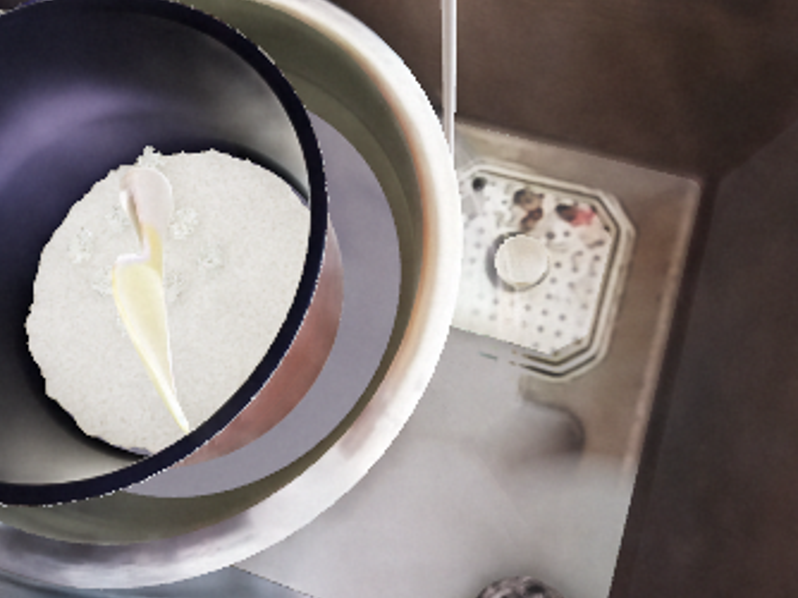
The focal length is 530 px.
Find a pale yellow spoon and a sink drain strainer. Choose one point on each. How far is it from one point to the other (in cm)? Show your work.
Pale yellow spoon: at (130, 281), depth ≈ 22.2 cm
Sink drain strainer: at (524, 235), depth ≈ 35.4 cm
Offset in the image plane ≈ 20.5 cm
Depth offset = 35.4 − 22.2 = 13.2 cm
Total distance = √(offset in the image plane² + depth offset²) = √(20.5² + 13.2²) = 24.4 cm
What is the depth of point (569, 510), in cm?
32.4
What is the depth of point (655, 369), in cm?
32.8
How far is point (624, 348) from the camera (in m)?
0.339
